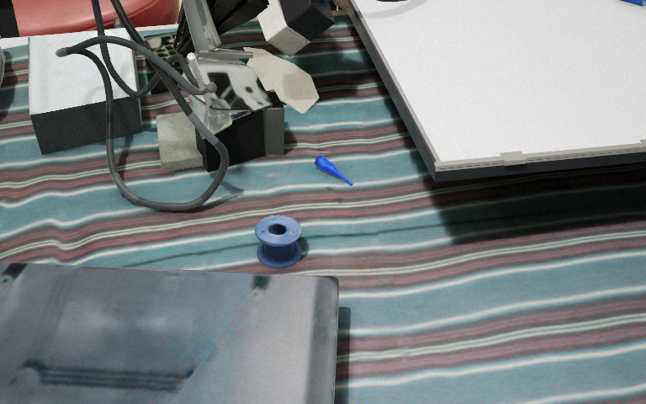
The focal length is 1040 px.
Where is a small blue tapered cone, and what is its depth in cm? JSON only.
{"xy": [320, 161], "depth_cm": 75.2}
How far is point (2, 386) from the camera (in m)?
0.556
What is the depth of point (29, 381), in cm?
55.8
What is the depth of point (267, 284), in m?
0.615
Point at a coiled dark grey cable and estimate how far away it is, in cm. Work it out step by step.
Pixel: (156, 62)
Edge pixels: (120, 37), (198, 206)
Size in the image = √((198 − 120)² + (206 − 37)²) = 186 px
True size ≈ 12.7 cm
Distance from the camera = focal length × true size / size in the image = 1040 × 12.7 / 186 = 71.0 cm
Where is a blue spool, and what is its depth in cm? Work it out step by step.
Pixel: (272, 236)
Edge pixels: (278, 215), (278, 268)
Size in the image = 268 − 215 = 53 px
True size ≈ 3.5 cm
Distance from the camera = focal length × true size / size in the image = 1040 × 3.5 / 53 = 68.7 cm
